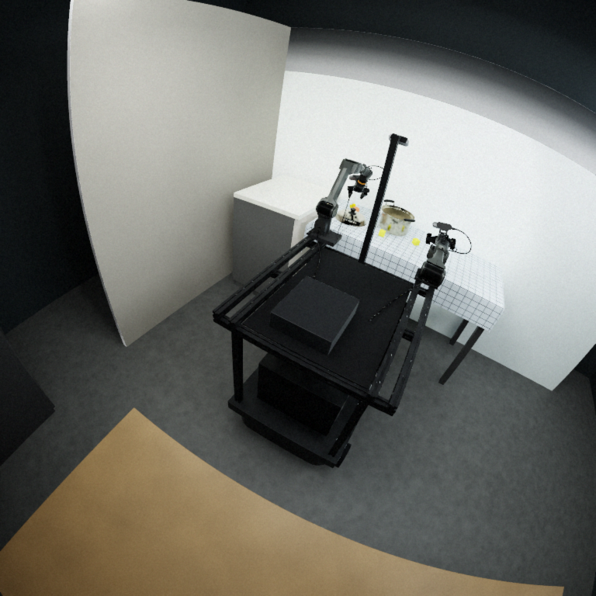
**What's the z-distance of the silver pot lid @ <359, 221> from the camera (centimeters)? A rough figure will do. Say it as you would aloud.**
One hundred eighty-one centimetres

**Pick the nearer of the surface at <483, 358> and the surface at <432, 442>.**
The surface at <432, 442>

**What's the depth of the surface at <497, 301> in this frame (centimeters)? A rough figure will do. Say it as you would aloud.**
One hundred forty-two centimetres

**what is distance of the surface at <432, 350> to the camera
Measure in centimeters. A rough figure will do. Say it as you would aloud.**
Two hundred thirteen centimetres

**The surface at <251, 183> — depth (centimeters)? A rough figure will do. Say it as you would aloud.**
Two hundred twenty centimetres

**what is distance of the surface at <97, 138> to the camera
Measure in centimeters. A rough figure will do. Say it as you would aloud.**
One hundred two centimetres

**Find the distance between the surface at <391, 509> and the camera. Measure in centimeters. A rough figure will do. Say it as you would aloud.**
One hundred twenty-two centimetres

